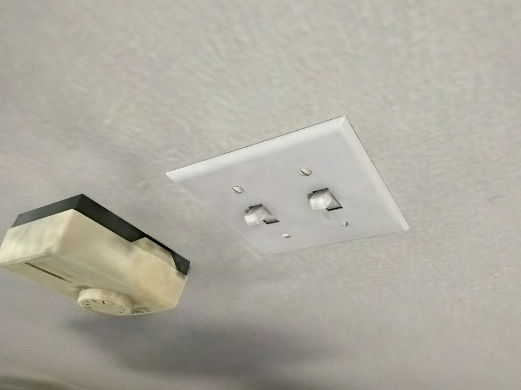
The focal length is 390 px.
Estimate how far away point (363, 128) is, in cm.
19.2
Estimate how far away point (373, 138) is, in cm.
19.7
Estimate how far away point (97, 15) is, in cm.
15.3
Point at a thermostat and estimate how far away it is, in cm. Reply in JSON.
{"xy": [88, 257], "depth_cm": 25.1}
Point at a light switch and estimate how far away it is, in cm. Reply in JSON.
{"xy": [261, 211], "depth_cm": 24.3}
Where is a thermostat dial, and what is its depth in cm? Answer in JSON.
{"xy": [107, 307], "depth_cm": 29.1}
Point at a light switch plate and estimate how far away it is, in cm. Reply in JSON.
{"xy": [284, 186], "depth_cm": 22.8}
